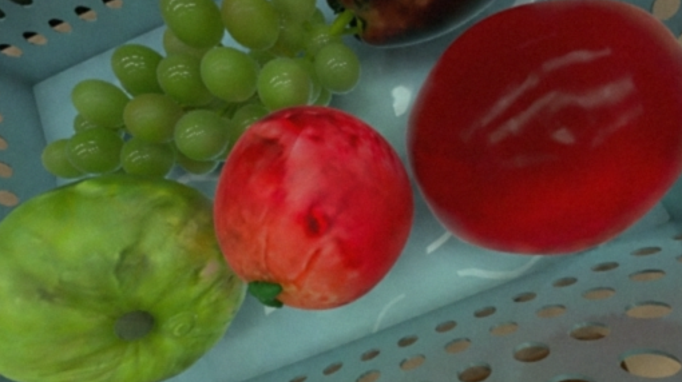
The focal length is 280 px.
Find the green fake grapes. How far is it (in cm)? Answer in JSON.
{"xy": [202, 90], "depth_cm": 10.3}
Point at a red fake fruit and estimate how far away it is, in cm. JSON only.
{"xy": [581, 163], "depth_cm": 6.0}
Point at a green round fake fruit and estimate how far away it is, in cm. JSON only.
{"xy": [162, 299], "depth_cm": 8.3}
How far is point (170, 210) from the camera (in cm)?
8.7
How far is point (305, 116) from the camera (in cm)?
7.9
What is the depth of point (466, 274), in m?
0.123
